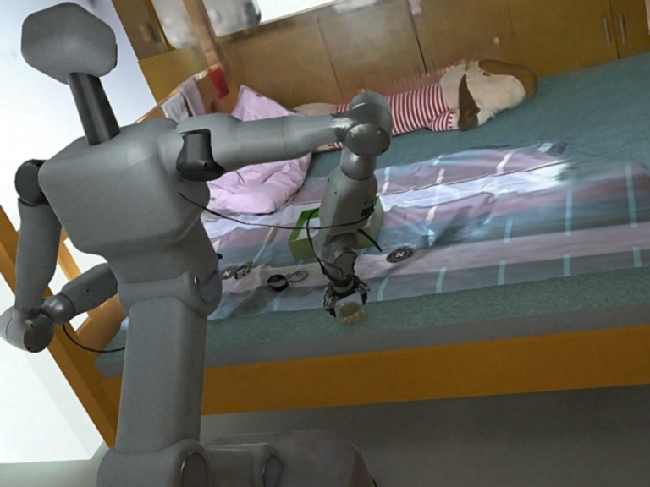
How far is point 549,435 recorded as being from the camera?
79.76 inches

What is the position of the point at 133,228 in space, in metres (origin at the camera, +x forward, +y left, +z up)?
(1.534, 0.398, 0.031)

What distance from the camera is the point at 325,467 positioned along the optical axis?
1.825 metres

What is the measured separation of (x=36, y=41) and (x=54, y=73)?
0.262 feet

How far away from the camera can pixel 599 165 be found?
2230 millimetres

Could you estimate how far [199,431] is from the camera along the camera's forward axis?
157.9cm

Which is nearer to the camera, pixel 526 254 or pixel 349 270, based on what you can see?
pixel 349 270

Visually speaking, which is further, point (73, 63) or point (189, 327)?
point (189, 327)

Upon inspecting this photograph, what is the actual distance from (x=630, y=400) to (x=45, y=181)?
5.290 ft

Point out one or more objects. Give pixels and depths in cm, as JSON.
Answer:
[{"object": "plush dog toy", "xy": [487, 81], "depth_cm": 275.8}, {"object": "beige watch", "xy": [345, 310], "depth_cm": 195.1}]

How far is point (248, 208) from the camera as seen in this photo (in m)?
2.727

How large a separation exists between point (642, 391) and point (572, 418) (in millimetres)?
210

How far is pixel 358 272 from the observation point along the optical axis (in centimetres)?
212.9

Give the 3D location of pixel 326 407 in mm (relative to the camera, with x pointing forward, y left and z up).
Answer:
(2440, -4, -543)

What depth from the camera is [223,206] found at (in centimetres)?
277.3

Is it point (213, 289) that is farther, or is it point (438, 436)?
point (438, 436)

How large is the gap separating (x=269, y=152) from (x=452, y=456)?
3.620ft

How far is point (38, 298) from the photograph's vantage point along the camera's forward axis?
5.550ft
